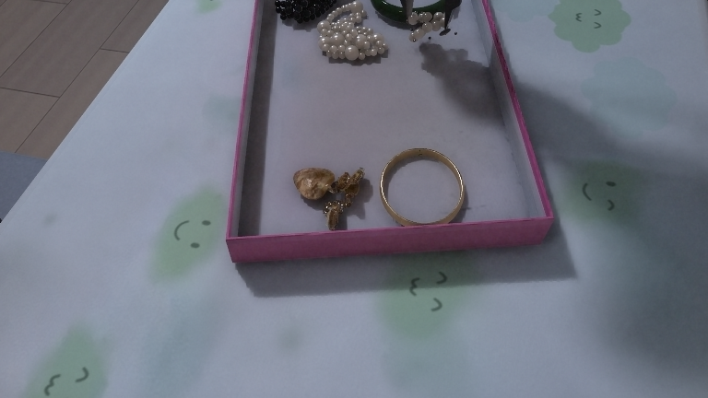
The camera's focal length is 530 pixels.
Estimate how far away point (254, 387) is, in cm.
29.2
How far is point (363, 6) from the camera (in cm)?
48.2
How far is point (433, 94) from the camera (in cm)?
41.1
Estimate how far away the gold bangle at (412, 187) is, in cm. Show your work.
Real span ≈ 5.6 cm
Edge pixels: (379, 189), (463, 184)
Apparent span = √((463 - 379)² + (189 - 184)²) = 84 px
Distance from the camera = focal length × real span / apparent span = 530 × 5.6 / 84 = 35.3 cm
